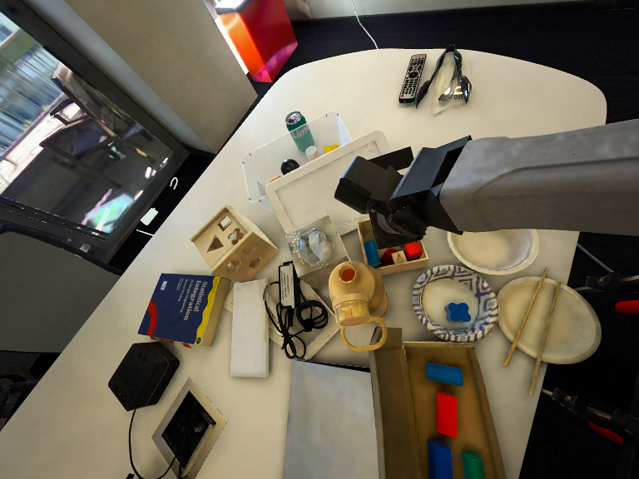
If I'm looking through this camera, how far away is the wooden shape sorter at <241, 254>? Report lengths in m. Round it.
0.56 metres.
Please compute the straight-line distance between the point at <577, 417> and the point at <537, 387>. Report lengths in m. Round it.
0.88 metres.
For this image, determine the depth of the patterned paper bowl at <455, 284>. Report lengths in m. Round it.
0.49 metres.
Say the depth of the blue thick book at <179, 309>. Report lengths in m. Round it.
0.63 metres.
What's the distance from my viewpoint to the point at <537, 387>? Report lengths in m. Round it.
0.39 metres.
At what distance from the camera does the white rectangular block at <255, 317> appear? Report lengths in m. Round it.
0.57 metres.
